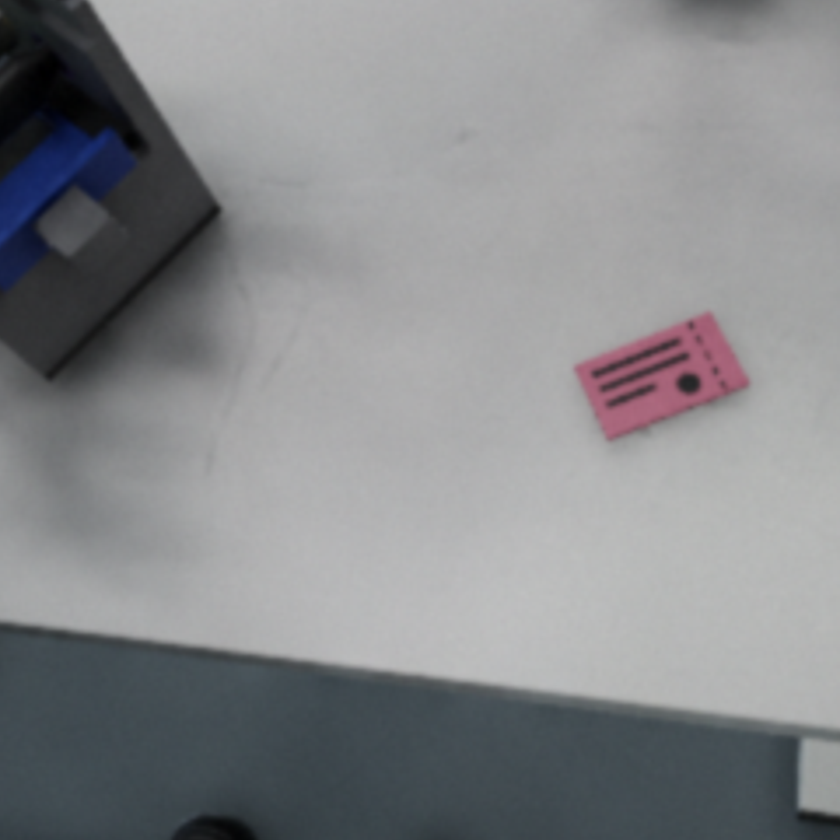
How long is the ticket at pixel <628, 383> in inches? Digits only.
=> 2.2
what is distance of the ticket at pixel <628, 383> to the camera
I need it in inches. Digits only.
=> 16.0
